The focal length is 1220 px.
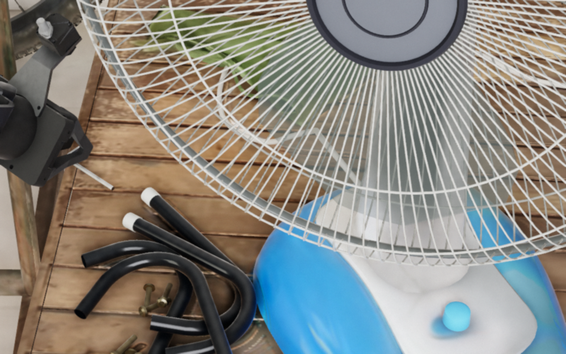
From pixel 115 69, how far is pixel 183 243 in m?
0.250

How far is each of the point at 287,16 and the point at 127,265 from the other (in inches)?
15.11

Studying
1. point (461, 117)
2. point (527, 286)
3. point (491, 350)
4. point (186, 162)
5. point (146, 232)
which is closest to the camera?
point (461, 117)

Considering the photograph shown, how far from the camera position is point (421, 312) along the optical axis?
95.2 cm

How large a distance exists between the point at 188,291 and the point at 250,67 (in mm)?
331

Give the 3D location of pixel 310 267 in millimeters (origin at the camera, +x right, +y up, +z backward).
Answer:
(23, -74, -991)

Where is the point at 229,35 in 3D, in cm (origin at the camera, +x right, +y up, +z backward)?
(-5.8, 15.2, -130.1)

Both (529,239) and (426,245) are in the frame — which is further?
(426,245)

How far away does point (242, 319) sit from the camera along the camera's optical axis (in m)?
0.988

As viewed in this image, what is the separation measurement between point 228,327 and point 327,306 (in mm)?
84

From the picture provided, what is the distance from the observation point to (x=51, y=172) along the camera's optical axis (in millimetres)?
1077

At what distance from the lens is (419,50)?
0.707m

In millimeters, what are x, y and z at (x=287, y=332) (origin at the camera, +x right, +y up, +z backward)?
(4, -125, -980)

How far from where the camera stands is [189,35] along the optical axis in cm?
129.8

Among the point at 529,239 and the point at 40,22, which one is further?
the point at 40,22

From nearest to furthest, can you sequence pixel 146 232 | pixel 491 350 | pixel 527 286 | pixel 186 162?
1. pixel 186 162
2. pixel 491 350
3. pixel 527 286
4. pixel 146 232

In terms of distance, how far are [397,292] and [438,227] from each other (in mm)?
66

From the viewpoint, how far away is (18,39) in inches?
69.00

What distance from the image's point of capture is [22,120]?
1025mm

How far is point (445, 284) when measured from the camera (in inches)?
38.19

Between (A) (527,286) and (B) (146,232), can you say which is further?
(B) (146,232)

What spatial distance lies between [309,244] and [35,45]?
884mm

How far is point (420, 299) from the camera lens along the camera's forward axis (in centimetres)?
96.0
